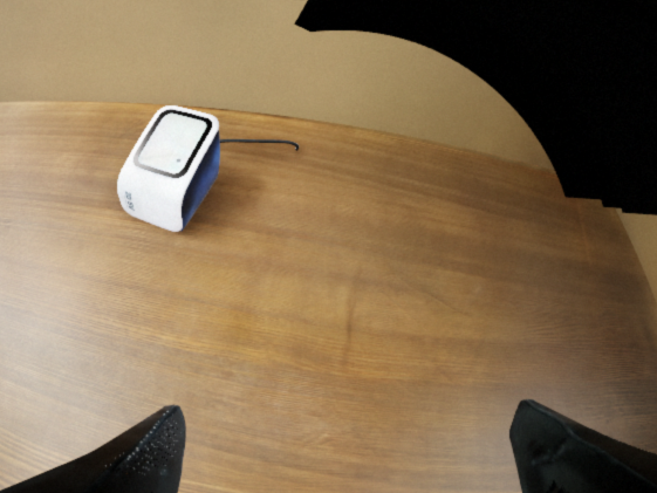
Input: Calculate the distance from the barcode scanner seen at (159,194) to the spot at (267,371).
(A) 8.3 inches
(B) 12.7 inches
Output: A
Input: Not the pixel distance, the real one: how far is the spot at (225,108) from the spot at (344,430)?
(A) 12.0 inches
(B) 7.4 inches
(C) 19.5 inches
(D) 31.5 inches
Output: C
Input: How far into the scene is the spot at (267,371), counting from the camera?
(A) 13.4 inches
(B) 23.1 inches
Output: A
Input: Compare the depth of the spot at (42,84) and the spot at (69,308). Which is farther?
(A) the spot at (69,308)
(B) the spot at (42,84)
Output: B
